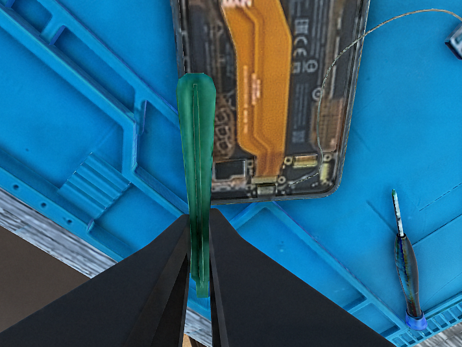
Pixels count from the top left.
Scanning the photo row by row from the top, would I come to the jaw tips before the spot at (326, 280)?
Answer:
yes
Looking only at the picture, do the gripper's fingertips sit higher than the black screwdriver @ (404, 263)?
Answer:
yes
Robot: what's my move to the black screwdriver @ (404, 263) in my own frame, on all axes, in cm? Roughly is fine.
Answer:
12cm to the right, 6cm down, 4cm forward
